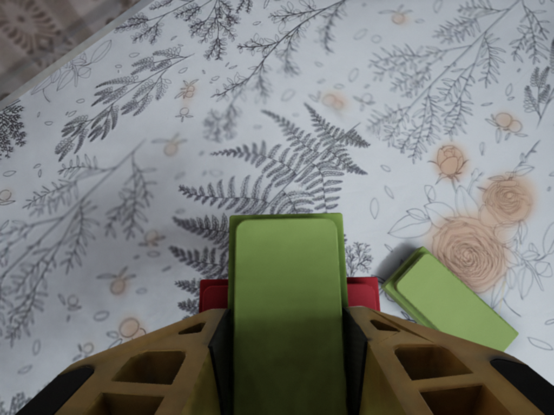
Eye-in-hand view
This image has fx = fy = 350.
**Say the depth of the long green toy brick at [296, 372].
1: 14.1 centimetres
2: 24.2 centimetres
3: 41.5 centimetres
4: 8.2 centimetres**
4

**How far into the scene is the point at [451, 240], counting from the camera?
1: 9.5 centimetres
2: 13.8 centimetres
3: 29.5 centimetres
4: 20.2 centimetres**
4

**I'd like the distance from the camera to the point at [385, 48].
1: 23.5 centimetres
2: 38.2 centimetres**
1

